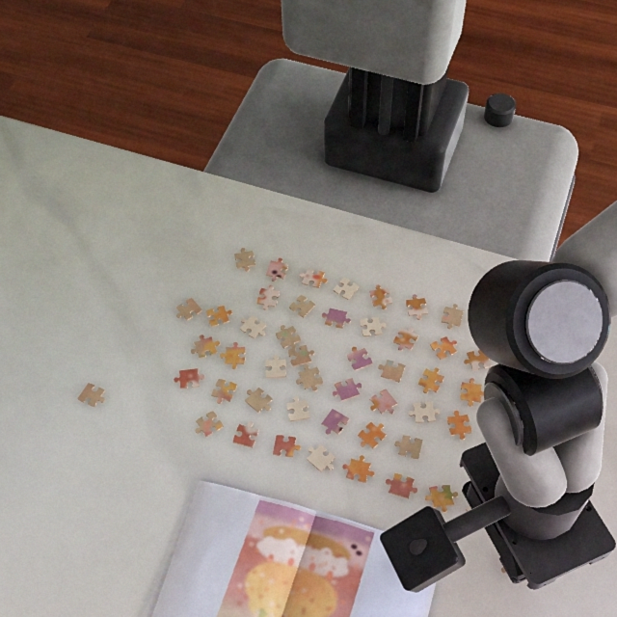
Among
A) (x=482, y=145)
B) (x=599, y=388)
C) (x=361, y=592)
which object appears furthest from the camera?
(x=482, y=145)

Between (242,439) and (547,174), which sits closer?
(242,439)

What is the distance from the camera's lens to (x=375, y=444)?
0.799 meters

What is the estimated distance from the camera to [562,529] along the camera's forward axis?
62.0 cm

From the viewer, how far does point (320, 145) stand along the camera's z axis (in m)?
1.277

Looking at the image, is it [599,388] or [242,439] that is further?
[242,439]

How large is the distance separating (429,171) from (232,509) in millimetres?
583

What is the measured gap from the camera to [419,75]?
0.914 metres

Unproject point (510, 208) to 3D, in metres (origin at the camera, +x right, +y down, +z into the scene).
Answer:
(0.258, -0.128, 1.213)

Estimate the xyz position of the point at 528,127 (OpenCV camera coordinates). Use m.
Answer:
(0.299, -0.245, 1.288)

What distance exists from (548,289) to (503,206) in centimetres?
72.6

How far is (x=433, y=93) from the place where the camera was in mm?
1126

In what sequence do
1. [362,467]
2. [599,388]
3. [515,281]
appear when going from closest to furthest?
[515,281], [599,388], [362,467]

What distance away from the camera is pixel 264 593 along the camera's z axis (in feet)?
2.389

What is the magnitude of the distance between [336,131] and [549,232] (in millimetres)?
300

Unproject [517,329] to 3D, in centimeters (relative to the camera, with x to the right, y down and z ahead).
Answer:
(11.2, 1.1, 51.1)

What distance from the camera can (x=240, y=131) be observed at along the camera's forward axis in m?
1.294

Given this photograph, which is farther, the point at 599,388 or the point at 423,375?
the point at 423,375

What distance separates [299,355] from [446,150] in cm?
44.2

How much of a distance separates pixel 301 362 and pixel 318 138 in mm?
522

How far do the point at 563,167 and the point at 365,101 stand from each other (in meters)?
0.298

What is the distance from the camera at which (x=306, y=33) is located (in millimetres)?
921

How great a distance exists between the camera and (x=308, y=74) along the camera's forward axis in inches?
53.15
